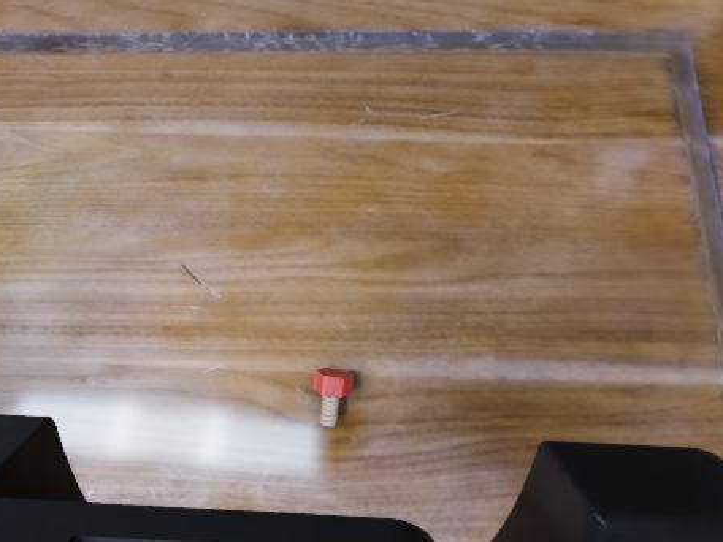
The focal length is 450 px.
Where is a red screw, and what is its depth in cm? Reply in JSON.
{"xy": [335, 382], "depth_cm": 28.2}
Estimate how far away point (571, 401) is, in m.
0.300
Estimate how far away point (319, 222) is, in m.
0.334
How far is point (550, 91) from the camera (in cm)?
36.1
